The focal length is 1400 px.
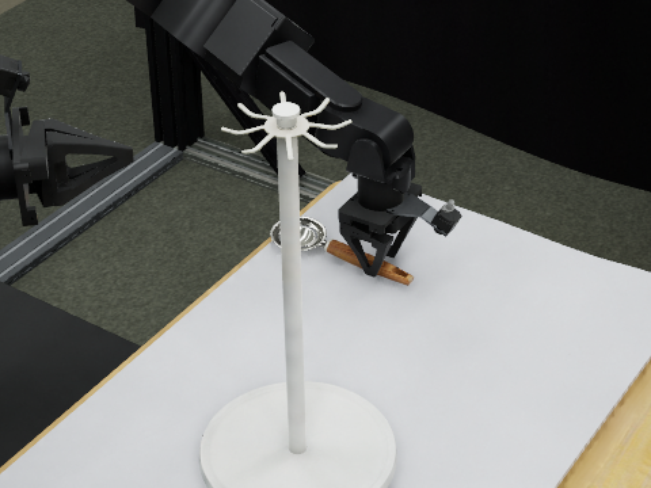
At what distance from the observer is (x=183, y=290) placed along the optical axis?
8.872ft

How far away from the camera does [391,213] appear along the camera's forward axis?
167.6 cm

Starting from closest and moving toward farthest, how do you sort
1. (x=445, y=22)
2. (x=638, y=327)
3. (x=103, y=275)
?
(x=638, y=327) < (x=103, y=275) < (x=445, y=22)

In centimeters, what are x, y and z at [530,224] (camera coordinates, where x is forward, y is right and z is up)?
(288.0, 42.4, 4.1)

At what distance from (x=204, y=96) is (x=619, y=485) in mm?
2009

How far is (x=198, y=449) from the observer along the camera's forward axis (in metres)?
1.505

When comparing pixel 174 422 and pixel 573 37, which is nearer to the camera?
pixel 174 422

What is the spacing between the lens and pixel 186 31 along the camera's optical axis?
177.1 centimetres

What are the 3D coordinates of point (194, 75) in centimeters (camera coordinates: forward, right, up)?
(303.0, -28.4, 36.7)

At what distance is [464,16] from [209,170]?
0.647m

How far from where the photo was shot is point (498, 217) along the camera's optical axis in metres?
2.900

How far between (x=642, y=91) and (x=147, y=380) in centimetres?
158.3

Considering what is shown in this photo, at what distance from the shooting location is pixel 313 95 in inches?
65.43

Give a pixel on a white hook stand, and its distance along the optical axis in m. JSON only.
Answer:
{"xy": [266, 424], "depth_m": 1.520}

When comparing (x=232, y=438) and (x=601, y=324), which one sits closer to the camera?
(x=232, y=438)

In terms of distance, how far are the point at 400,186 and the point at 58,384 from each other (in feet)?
2.363

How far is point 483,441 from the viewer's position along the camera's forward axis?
59.60 inches

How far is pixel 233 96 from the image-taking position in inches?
114.79
